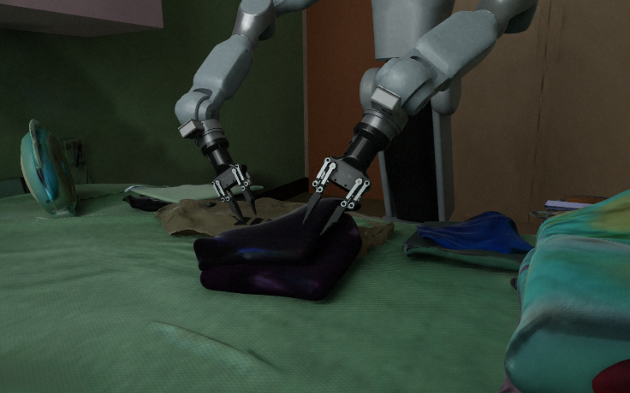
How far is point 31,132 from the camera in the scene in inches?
45.57

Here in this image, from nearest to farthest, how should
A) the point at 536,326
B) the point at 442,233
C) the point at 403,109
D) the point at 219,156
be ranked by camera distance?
the point at 536,326
the point at 403,109
the point at 442,233
the point at 219,156

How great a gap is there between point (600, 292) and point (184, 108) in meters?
0.930

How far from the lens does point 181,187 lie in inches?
59.61

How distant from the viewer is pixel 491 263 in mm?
861

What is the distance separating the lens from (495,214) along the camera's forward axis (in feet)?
3.703

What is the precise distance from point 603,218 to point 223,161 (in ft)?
2.456

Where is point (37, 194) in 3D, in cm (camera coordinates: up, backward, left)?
(0.5, -116.5, 71.3)

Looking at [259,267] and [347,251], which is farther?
[347,251]

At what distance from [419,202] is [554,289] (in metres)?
1.082

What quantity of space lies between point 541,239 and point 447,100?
706 millimetres

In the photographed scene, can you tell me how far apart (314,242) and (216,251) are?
0.566 feet

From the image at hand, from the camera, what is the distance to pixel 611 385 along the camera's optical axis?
1.087 ft

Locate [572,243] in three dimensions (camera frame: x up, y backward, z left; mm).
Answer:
(-52, -527, -282)

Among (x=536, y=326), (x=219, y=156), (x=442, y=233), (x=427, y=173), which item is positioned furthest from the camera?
(x=427, y=173)

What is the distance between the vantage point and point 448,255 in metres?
0.871

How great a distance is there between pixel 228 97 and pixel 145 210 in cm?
39.6

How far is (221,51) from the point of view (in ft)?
3.914

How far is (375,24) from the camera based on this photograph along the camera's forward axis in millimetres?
1323

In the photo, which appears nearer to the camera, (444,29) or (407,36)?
(444,29)

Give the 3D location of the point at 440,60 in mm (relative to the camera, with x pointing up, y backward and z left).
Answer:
(240, -838, -220)

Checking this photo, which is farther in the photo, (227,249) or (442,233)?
(442,233)

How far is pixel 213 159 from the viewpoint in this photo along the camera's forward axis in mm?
1087
